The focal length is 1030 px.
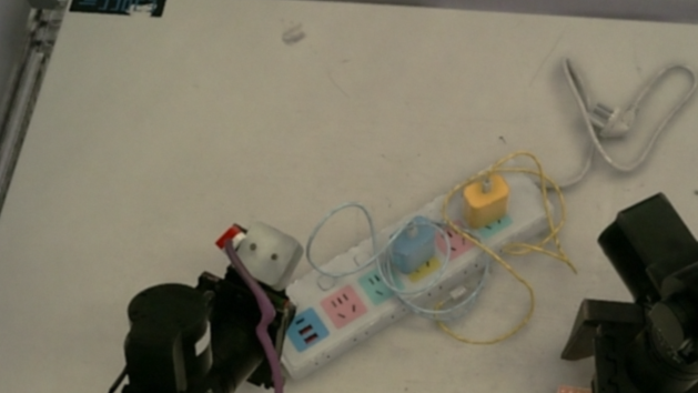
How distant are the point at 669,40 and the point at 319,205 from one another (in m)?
0.434

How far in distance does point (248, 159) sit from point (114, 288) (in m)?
0.192

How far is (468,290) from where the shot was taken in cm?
99.7

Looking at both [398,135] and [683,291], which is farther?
[398,135]

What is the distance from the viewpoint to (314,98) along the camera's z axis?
1.128 meters

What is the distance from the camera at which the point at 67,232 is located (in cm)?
106.5

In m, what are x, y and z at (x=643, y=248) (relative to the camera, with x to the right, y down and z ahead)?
(0.212, 0.037, 0.732)

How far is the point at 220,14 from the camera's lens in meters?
1.197

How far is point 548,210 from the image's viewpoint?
3.276 feet

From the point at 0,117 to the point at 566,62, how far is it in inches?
26.15

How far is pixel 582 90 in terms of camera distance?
3.609ft

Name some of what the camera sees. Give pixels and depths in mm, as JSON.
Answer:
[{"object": "blue cable", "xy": [311, 262], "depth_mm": 865}, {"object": "white power cord", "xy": [616, 128], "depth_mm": 1050}, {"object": "yellow plug", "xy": [483, 212], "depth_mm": 969}]

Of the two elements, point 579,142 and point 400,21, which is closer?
point 579,142

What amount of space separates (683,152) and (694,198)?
0.055 meters

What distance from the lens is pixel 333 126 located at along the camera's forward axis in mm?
1108

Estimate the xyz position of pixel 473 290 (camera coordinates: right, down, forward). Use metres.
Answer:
(0.121, 0.092, 0.997)

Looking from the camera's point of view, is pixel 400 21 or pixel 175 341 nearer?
pixel 175 341

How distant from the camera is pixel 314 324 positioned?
95.8 centimetres
